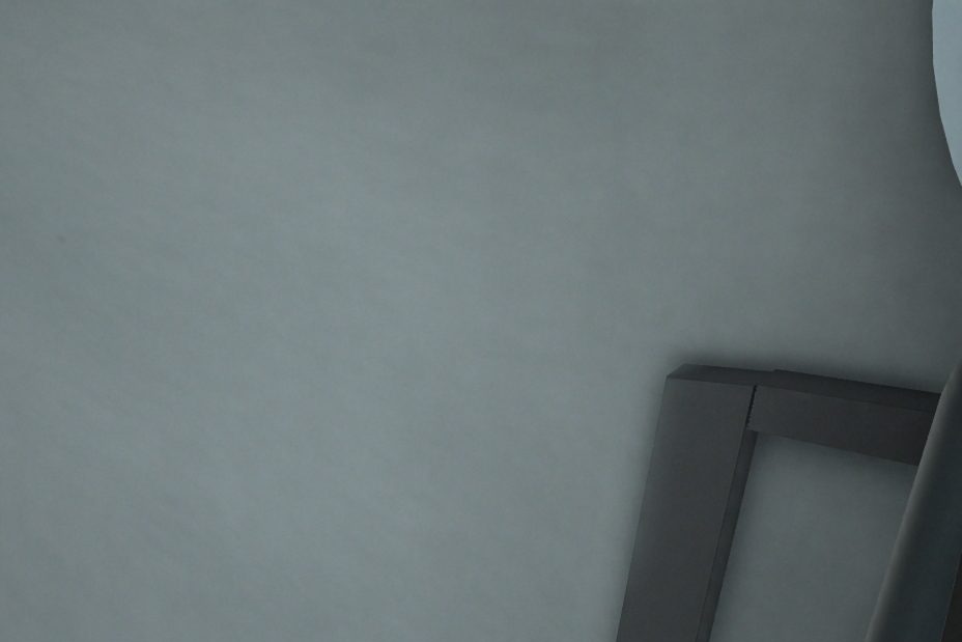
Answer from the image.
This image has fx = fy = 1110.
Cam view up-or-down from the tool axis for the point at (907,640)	down
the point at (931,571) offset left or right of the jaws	0.05 metres right
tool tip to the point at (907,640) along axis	0.03 metres
